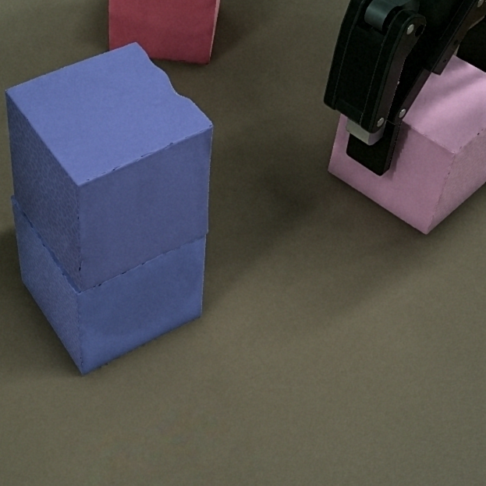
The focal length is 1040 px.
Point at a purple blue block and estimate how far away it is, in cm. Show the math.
Pixel: (163, 307)
Endpoints: (21, 279), (201, 315)
Span in the image = √((201 - 21)² + (315 - 279)²) = 184 px
Real span ≈ 8.4 cm
Distance from the camera = focal length × real span / span in the image = 1040 × 8.4 / 184 = 47.5 cm
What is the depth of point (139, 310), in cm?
44.1
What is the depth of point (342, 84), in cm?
44.2
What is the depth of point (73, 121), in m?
0.385
